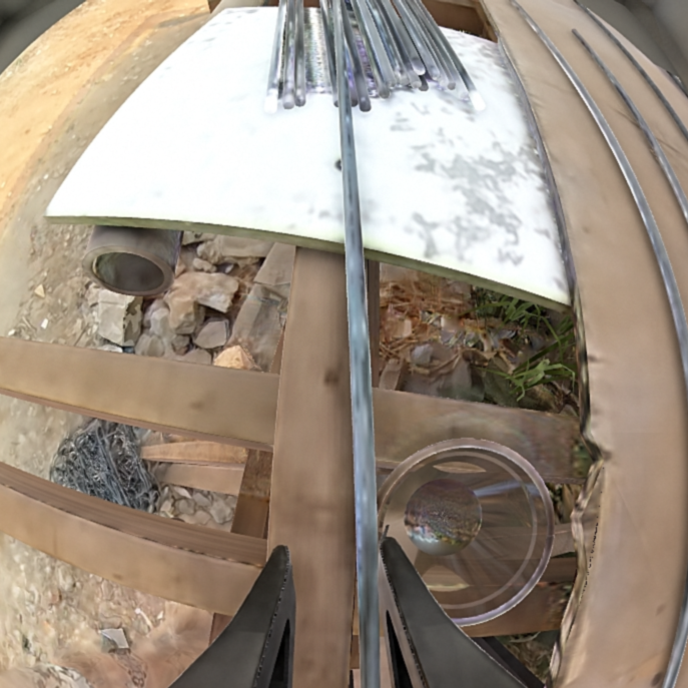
(1) Which way, up or down in its own camera frame, should the end effector shift to point directly at the spot at x=379, y=36?
Solution: up
(2) Which way, up or down in its own camera frame, should the end effector shift to point directly at the grey metal rod at x=683, y=130?
Solution: up
(3) Which way, up or down in its own camera frame, should the end effector shift to point directly at the loose steel rod at x=361, y=317?
Solution: up
(4) Which way, up or down in its own camera frame, should the end effector shift to point directly at the steel rod at x=681, y=335?
Solution: up
